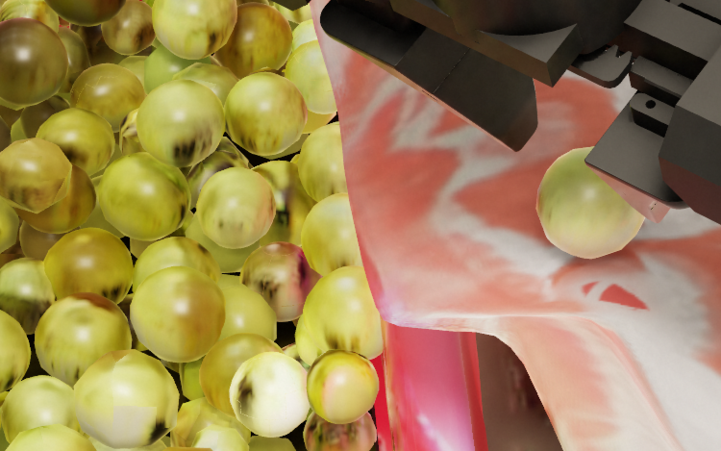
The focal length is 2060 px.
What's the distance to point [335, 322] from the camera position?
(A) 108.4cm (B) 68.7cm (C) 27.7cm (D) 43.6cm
B
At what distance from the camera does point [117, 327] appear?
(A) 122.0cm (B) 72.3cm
B
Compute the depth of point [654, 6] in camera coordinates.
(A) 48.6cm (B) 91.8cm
A
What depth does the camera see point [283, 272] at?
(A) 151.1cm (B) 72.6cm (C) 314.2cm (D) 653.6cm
B
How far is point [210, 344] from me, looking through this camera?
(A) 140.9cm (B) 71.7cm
B
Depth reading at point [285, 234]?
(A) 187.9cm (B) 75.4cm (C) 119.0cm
B
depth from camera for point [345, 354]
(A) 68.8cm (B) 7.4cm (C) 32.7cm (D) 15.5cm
A
